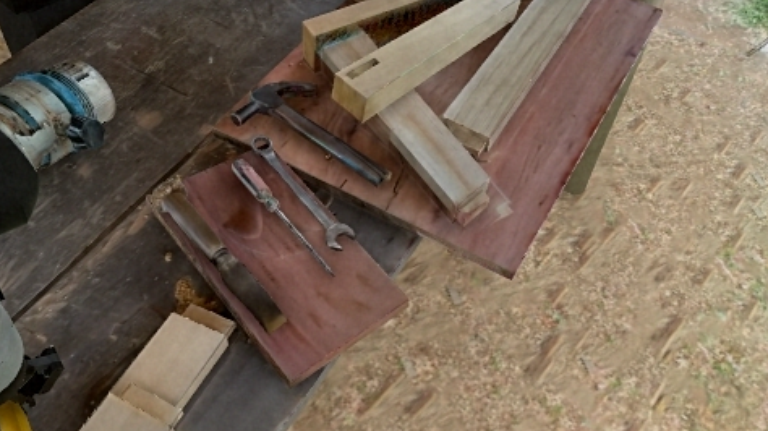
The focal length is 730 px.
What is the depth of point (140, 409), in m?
0.81
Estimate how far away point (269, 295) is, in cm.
91.8
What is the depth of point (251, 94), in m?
1.12
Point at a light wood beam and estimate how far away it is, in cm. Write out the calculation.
Position in the image: (394, 125)
Edge pixels: (412, 176), (456, 138)
Size in pixels = sqrt((456 - 412)^2 + (176 - 138)^2) = 58 px
Actual size: about 8.9 cm
Distance = focal length * actual size / size in pixels = 730 * 8.9 / 58 = 112.0 cm
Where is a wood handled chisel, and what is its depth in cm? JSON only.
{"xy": [172, 188], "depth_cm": 95.2}
